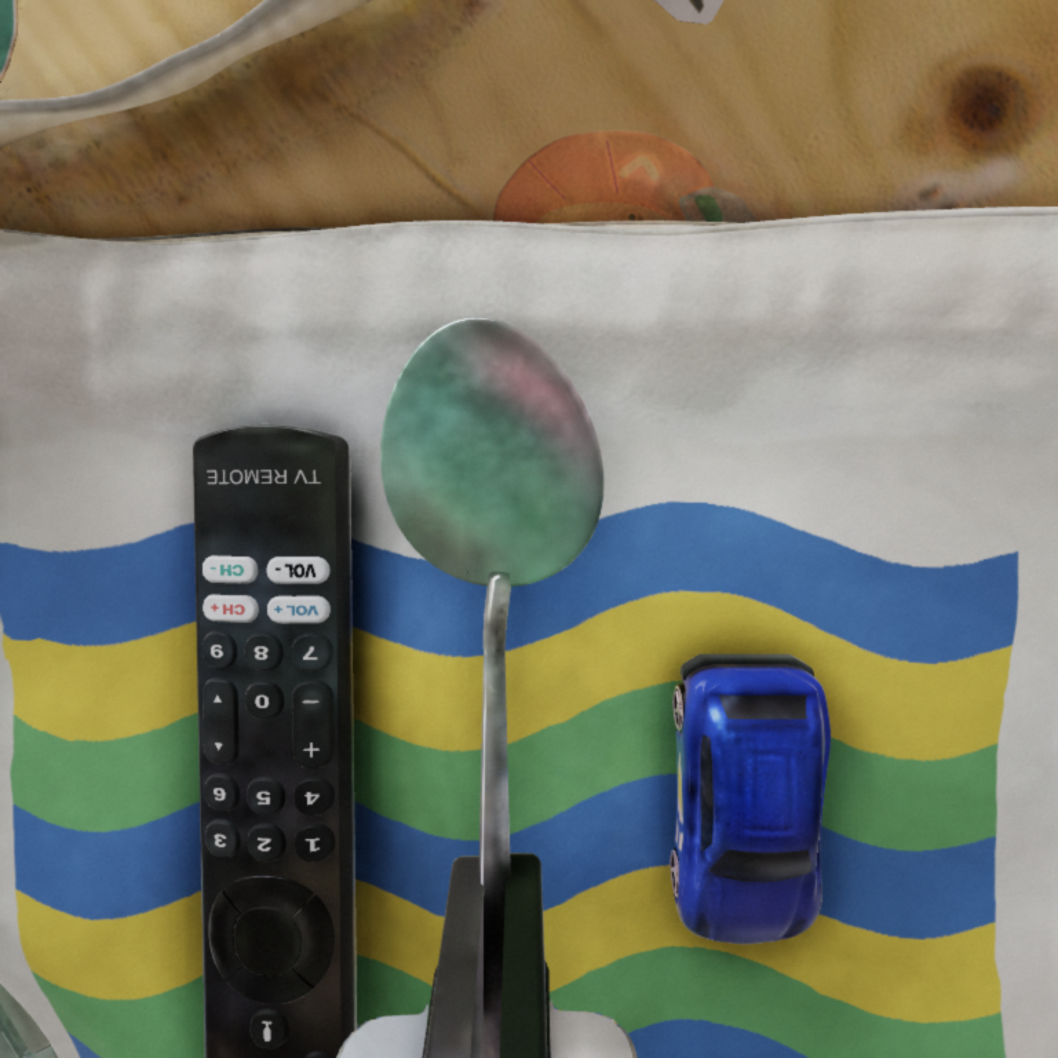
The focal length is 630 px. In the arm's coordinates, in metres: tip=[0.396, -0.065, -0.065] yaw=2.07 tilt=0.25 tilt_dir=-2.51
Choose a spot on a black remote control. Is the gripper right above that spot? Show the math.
Black remote control: at (285, 597)
Where the gripper would land: (509, 802)
Error right in the image ≈ -0.050 m
Error up in the image ≈ 0.053 m
Image right, in the arm's axes = (cos(yaw), sin(yaw)) = (cos(2.07), sin(2.07)) = (-0.479, 0.878)
Image up, in the arm's axes = (-sin(yaw), cos(yaw)) = (-0.878, -0.479)
Move = error right × image right + error up × image up = -0.050 × (-0.479, 0.878) + 0.053 × (-0.878, -0.479) = (-0.023, -0.069) m
New position = tip + move = (0.396, -0.065) + (-0.023, -0.069) = (0.373, -0.134) m
Distance to move = √((-0.023)² + (-0.069)²) = 0.073 m
Lined up (within 0.02 m)? 0.073 ≥ 0.02, so no
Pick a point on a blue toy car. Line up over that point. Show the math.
Blue toy car: at (773, 732)
Where the gripper would land: (509, 802)
Error right in the image ≈ 0.057 m
Error up in the image ≈ 0.027 m
Image right, in the arm's axes = (cos(yaw), sin(yaw)) = (cos(2.07), sin(2.07)) = (-0.479, 0.878)
Image up, in the arm's axes = (-sin(yaw), cos(yaw)) = (-0.878, -0.479)
Move = error right × image right + error up × image up = 0.057 × (-0.479, 0.878) + 0.027 × (-0.878, -0.479) = (-0.051, 0.037) m
New position = tip + move = (0.396, -0.065) + (-0.051, 0.037) = (0.345, -0.028) m
Distance to move = √((-0.051)² + 0.037²) = 0.063 m
Lined up before moving (within 0.02 m)? 0.063 ≥ 0.02, so no
